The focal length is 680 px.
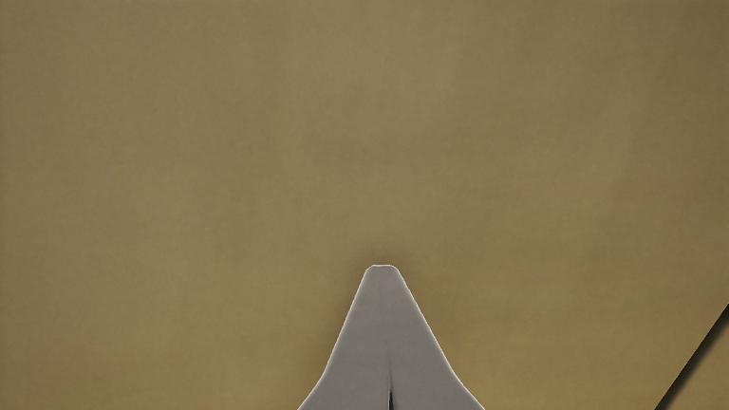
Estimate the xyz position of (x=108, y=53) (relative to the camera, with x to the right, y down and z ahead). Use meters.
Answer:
(-0.031, -0.018, 0.081)

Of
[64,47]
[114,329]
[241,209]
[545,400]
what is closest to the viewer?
[64,47]

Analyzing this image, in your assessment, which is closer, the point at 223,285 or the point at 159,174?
the point at 159,174

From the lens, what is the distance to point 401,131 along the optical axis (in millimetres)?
94

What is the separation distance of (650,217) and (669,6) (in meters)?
0.041

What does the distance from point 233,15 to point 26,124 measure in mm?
33

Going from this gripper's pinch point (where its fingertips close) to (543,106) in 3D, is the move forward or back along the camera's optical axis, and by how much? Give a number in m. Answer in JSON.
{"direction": "back", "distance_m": 0.020}

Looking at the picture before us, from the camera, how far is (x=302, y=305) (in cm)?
12.3

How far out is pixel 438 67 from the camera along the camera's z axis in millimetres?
86

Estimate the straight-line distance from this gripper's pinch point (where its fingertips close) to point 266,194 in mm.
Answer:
26

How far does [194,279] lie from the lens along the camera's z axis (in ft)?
0.378

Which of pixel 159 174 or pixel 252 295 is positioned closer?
pixel 159 174

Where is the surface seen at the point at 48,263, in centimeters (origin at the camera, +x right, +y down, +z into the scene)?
(-5.1, 0.9, 10.9)

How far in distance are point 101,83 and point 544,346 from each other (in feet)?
0.327

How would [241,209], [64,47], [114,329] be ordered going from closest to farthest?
[64,47] < [241,209] < [114,329]

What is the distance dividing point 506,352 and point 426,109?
69 mm

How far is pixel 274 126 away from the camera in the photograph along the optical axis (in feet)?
0.301

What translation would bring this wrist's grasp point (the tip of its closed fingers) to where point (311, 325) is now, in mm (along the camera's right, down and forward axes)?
(-13, 8, 16)

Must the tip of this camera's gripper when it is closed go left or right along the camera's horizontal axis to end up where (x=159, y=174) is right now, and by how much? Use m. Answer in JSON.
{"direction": "left", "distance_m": 0.032}

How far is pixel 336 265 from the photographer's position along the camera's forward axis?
0.377 feet

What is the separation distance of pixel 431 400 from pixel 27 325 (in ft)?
0.277

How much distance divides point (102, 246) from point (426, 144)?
54 millimetres

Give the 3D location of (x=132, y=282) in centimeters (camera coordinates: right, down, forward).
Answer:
(-3.9, 1.3, 11.5)

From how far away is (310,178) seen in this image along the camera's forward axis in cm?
9.9

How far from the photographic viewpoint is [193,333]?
0.417 ft

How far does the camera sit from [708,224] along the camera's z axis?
11.4cm
